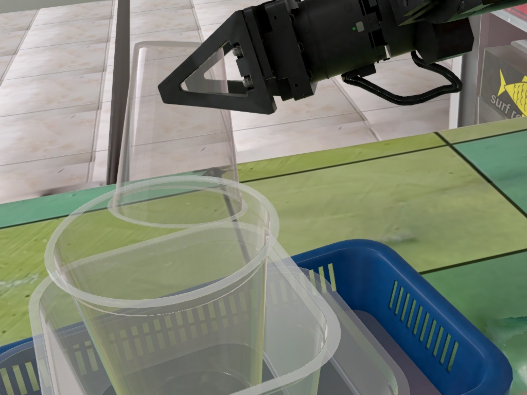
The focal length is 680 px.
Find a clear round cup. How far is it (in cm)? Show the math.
Location: (193, 293)
Endpoints: (57, 285), (266, 285)
Apparent span = 266 - 57 = 209 px
Physical span ~ 9.2 cm
Distance from the camera = focal length * physical span / apparent span = 680 * 9.2 / 209 = 29.9 cm
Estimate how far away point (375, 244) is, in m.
0.456
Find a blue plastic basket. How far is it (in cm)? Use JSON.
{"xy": [354, 266], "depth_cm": 46.0}
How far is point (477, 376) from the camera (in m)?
0.365
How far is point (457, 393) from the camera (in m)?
0.382
